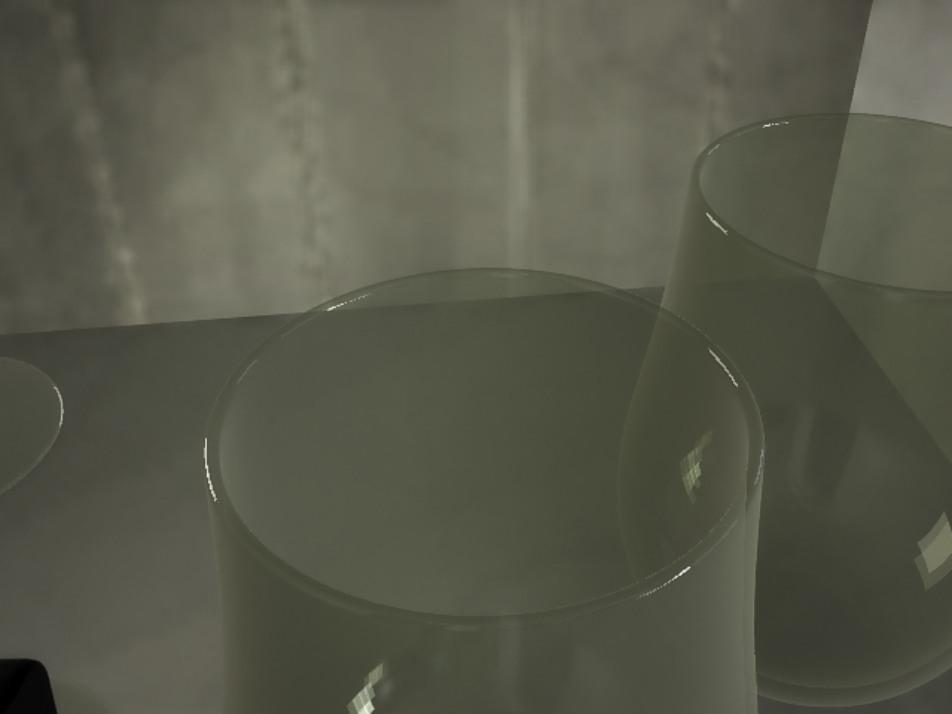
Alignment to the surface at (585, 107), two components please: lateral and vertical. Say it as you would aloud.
Two centimetres to the right, then zero centimetres up.
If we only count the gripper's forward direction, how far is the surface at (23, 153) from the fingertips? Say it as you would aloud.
Twenty-one centimetres.
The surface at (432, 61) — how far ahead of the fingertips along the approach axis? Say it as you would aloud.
Twenty-two centimetres.
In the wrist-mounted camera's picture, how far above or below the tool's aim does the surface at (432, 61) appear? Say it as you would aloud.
Two centimetres up.
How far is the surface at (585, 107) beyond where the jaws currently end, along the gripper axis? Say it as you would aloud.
Twenty-three centimetres.
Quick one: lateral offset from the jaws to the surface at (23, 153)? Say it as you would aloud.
Fourteen centimetres to the left.
